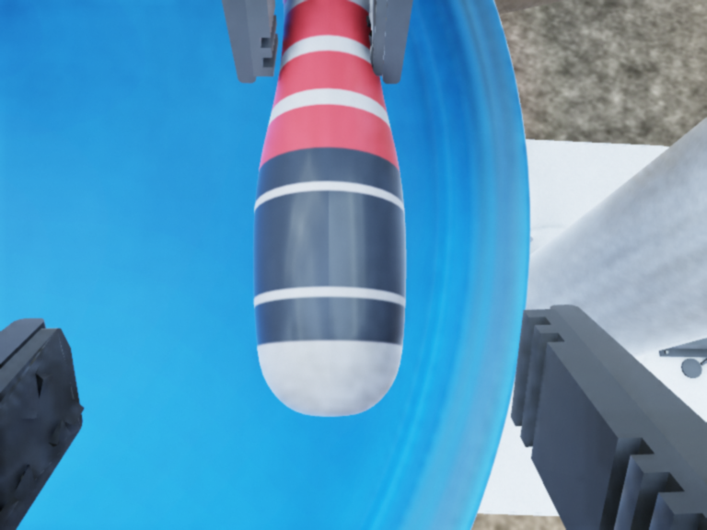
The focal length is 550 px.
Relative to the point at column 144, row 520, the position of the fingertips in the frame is higher.
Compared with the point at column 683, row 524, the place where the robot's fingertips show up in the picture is higher.
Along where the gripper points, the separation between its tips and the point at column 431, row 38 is 0.21m.
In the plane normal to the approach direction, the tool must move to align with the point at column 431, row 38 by 0.05m right and 0.04m up.
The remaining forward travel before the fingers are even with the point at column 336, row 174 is 0.04m.
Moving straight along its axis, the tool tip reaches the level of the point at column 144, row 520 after 0.09m.
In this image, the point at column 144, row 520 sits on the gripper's left.
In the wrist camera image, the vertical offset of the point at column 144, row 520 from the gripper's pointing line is 0.12m down.
